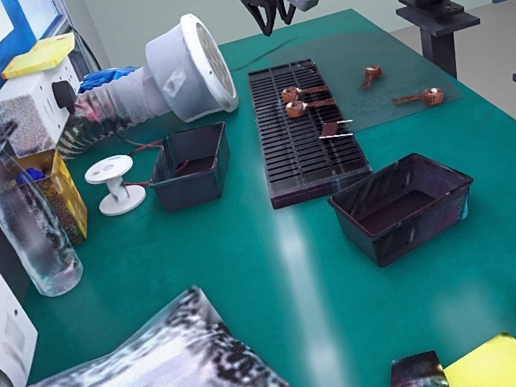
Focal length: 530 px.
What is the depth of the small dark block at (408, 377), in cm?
43.2
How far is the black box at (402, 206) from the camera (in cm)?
60.2
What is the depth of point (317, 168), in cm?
73.0
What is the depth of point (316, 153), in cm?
77.2
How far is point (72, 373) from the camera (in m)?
0.482
